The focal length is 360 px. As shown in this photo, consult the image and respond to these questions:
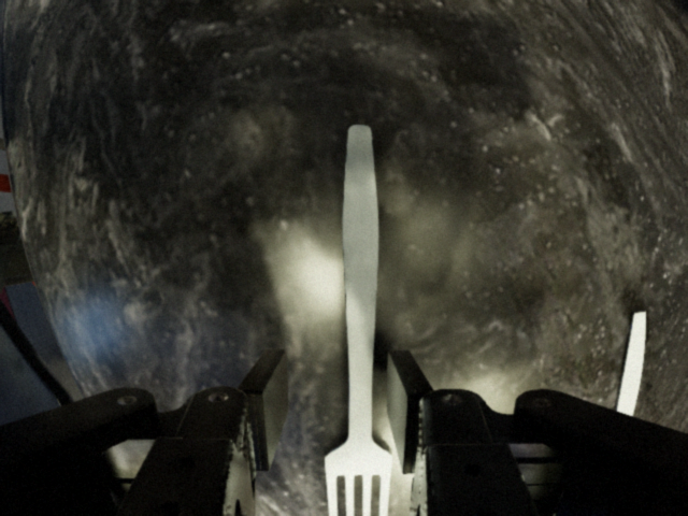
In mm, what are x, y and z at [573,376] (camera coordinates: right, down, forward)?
(95, 49, 120)

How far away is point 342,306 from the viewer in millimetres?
118

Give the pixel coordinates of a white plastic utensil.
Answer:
(635,347)

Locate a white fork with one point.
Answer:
(353, 461)

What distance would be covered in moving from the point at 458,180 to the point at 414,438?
8.3cm

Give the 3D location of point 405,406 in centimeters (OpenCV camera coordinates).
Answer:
(1.4, 3.4, 7.5)

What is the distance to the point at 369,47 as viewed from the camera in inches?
4.42

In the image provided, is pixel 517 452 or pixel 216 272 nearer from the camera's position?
pixel 517 452

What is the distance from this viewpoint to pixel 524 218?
116 millimetres

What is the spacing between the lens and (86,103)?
11.4 centimetres

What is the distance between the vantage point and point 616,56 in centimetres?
11.0

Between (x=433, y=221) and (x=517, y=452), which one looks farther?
(x=433, y=221)

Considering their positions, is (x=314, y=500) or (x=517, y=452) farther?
(x=314, y=500)

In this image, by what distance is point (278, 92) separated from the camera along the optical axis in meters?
0.114

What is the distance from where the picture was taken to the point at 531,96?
0.113 metres

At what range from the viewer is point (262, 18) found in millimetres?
112

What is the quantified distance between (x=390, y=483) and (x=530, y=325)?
3.28 inches

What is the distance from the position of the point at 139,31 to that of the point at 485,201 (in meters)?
0.156

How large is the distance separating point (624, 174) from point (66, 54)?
0.256 m
